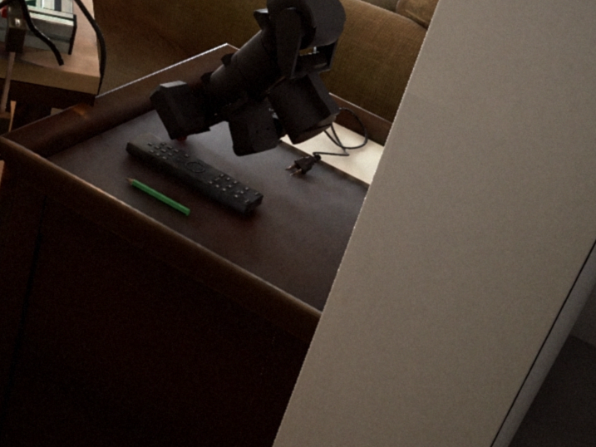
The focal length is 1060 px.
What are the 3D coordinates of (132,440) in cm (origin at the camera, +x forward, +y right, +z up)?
(124.0, -19.4, -25.5)

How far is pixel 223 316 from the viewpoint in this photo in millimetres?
1107

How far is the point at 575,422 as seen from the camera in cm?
220.9

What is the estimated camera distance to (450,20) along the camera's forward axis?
673 mm

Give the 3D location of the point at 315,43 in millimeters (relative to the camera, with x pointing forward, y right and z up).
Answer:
(1134, 19, 193)

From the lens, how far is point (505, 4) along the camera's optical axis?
2.147 ft

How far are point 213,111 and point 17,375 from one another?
405mm

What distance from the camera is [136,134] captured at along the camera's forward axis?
129.2cm

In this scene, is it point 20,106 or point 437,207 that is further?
point 20,106

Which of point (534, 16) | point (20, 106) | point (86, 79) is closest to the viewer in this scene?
point (534, 16)

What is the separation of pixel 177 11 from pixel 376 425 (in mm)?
1146

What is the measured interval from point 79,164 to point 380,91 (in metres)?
0.65

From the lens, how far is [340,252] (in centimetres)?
119.1

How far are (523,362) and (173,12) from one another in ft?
3.99

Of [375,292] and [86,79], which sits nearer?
[375,292]

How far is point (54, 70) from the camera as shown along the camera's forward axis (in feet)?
4.01

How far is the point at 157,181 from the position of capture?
1.21 metres
